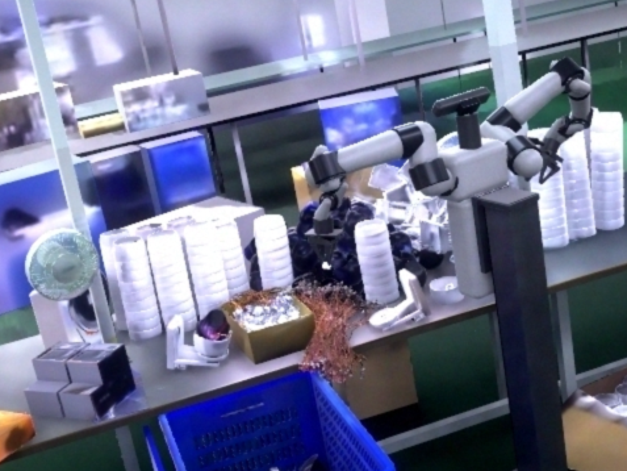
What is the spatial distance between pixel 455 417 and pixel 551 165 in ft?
3.469

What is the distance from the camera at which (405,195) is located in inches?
136.48

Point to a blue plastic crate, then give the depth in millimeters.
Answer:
(320, 434), 2868 millimeters

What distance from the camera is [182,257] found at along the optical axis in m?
3.116

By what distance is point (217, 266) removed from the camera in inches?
123.62

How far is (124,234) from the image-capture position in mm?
3213

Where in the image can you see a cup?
[270, 230]

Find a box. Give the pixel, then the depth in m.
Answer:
[88, 390], 2.662 m

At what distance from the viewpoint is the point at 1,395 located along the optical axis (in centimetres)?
294.9

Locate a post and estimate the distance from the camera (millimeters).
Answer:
[63, 167], 2810 millimeters

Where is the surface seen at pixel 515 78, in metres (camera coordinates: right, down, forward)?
(0.679, -0.527, 3.229)

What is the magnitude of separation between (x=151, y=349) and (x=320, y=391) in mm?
641

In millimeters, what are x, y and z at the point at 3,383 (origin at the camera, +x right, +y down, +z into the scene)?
(-972, 463, 3035)

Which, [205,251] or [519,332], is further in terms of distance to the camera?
[205,251]

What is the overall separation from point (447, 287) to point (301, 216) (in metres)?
0.563

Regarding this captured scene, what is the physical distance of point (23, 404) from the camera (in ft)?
9.374

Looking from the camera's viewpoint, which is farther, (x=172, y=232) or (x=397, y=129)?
(x=172, y=232)

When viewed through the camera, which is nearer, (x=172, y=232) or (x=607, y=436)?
(x=607, y=436)

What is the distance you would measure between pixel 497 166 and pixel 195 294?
1177 mm

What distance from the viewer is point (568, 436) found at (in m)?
2.993

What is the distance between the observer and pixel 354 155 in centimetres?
245.1
